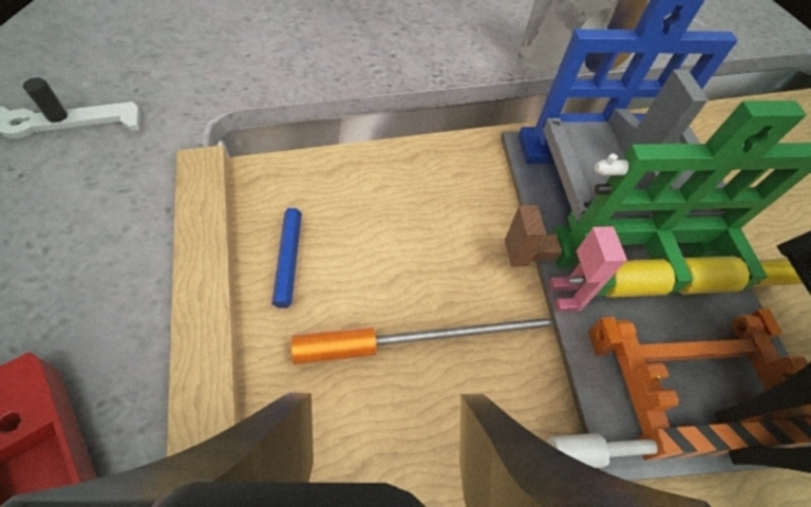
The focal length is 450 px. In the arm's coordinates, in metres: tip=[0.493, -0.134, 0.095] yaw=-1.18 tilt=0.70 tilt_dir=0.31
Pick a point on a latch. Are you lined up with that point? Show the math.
Latch: pixel (31, 120)
Spot straight below the gripper: (377, 485)
Offset right in the picture ≈ -0.266 m
Offset up in the picture ≈ 0.242 m
Picture right, in the arm's axes = (cos(yaw), sin(yaw)) = (cos(-1.18), sin(-1.18)) = (0.381, -0.925)
Picture up, in the arm's axes = (-sin(yaw), cos(yaw)) = (0.925, 0.381)
Move = offset right * picture right + offset up * picture up = -0.266 * (0.381, -0.925) + 0.242 * (0.925, 0.381) = (0.123, 0.338) m
New position = tip + move = (0.493, -0.134) + (0.123, 0.338) = (0.616, 0.204) m
Length of the move = sqrt(0.123^2 + 0.338^2) = 0.360 m
Lined up (within 0.02 m)? 0.360 >= 0.02, so no
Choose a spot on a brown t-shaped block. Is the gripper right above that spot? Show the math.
Brown t-shaped block: pixel (523, 233)
Spot straight below the gripper: (377, 485)
Offset right in the picture ≈ 0.084 m
Offset up in the picture ≈ 0.133 m
Picture right, in the arm's axes = (cos(yaw), sin(yaw)) = (cos(-1.18), sin(-1.18)) = (0.381, -0.925)
Picture up, in the arm's axes = (-sin(yaw), cos(yaw)) = (0.925, 0.381)
Move = offset right * picture right + offset up * picture up = 0.084 * (0.381, -0.925) + 0.133 * (0.925, 0.381) = (0.155, -0.027) m
New position = tip + move = (0.493, -0.134) + (0.155, -0.027) = (0.648, -0.161) m
Length of the move = sqrt(0.155^2 + (-0.027)^2) = 0.157 m
Lined up (within 0.02 m)? 0.157 >= 0.02, so no
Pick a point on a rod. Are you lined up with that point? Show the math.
Rod: pixel (331, 346)
Spot straight below the gripper: (377, 485)
Offset right in the picture ≈ -0.029 m
Offset up in the picture ≈ 0.068 m
Picture right, in the arm's axes = (cos(yaw), sin(yaw)) = (cos(-1.18), sin(-1.18)) = (0.381, -0.925)
Picture up, in the arm's axes = (-sin(yaw), cos(yaw)) = (0.925, 0.381)
Move = offset right * picture right + offset up * picture up = -0.029 * (0.381, -0.925) + 0.068 * (0.925, 0.381) = (0.052, 0.053) m
New position = tip + move = (0.493, -0.134) + (0.052, 0.053) = (0.545, -0.081) m
Length of the move = sqrt(0.052^2 + 0.053^2) = 0.074 m
Lined up (within 0.02 m)? 0.074 >= 0.02, so no
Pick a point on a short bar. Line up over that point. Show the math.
Short bar: pixel (284, 284)
Spot straight below the gripper: (377, 485)
Offset right in the picture ≈ -0.061 m
Offset up in the picture ≈ 0.111 m
Picture right, in the arm's axes = (cos(yaw), sin(yaw)) = (cos(-1.18), sin(-1.18)) = (0.381, -0.925)
Picture up, in the arm's axes = (-sin(yaw), cos(yaw)) = (0.925, 0.381)
Move = offset right * picture right + offset up * picture up = -0.061 * (0.381, -0.925) + 0.111 * (0.925, 0.381) = (0.079, 0.099) m
New position = tip + move = (0.493, -0.134) + (0.079, 0.099) = (0.572, -0.035) m
Length of the move = sqrt(0.079^2 + 0.099^2) = 0.127 m
Lined up already (within 0.02 m)? 0.127 >= 0.02, so no
